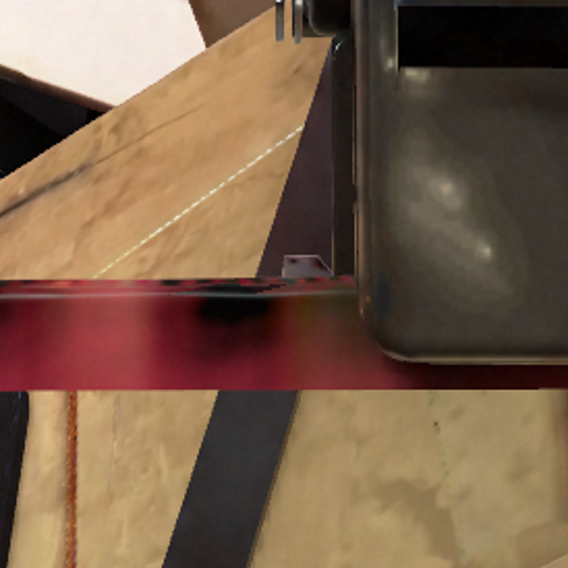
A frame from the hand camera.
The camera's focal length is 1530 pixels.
Could you work out the distance between the surface at (413, 121) and the surface at (351, 515)? No need to be exact.
Answer: 20 cm
From the camera's point of view, is the surface at (450, 102) or the surface at (40, 212) farther away?
Answer: the surface at (40, 212)
How far off is the surface at (320, 336) from whoever took this picture? No need to be exact.
Answer: 12 cm
How far away from the viewer does the surface at (351, 515) sit? No need to be exact.
Answer: 30 cm
